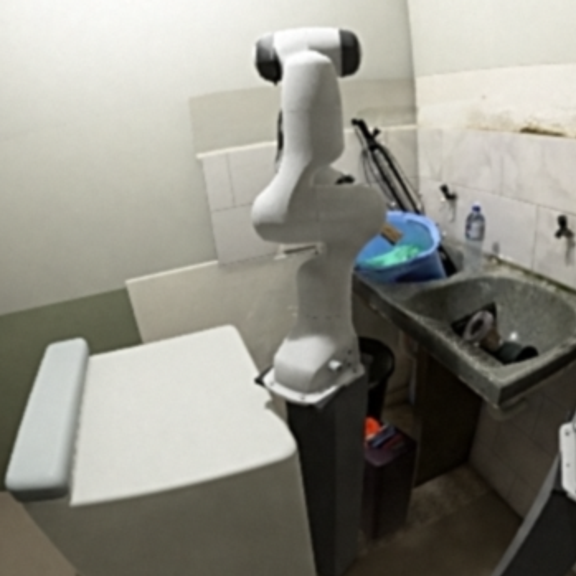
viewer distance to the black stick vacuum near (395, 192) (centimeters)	145
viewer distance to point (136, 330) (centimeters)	148
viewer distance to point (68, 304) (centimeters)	136
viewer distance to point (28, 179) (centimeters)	115
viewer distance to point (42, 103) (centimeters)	107
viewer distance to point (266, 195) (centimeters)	73
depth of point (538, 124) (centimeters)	98
